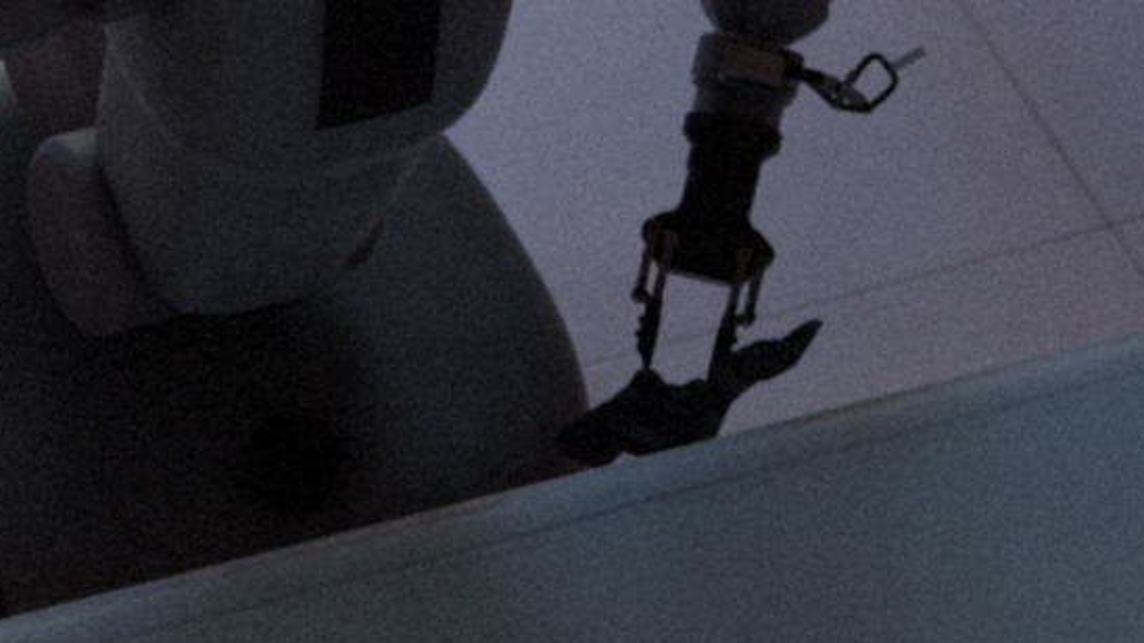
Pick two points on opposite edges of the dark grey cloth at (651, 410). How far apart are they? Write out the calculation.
True size ≈ 16.6 cm
Endpoints: (555, 439), (782, 373)
Size in pixels = √((782 − 555)² + (439 − 373)²) = 236 px
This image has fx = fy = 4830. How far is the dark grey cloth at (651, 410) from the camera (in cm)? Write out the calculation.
Depth = focal length × true size / size in pixels = 4830 × 16.6 / 236 = 339.7 cm
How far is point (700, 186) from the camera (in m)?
3.323
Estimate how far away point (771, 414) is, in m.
3.748
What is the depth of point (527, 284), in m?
3.460
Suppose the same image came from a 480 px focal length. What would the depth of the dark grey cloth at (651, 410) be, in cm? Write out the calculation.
Depth = focal length × true size / size in pixels = 480 × 16.6 / 236 = 33.8 cm
